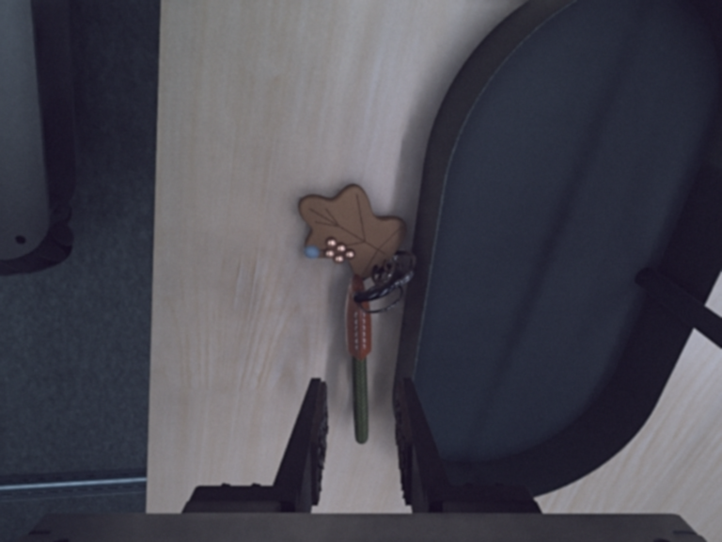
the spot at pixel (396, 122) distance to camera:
221 mm
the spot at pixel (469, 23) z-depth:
206 mm
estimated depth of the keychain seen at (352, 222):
234 mm
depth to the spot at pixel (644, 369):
310 mm
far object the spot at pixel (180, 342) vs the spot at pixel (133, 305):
the spot at pixel (133, 305)
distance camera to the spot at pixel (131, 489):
1318 mm
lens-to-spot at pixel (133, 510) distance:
1420 mm
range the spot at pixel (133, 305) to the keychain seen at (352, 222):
984 mm
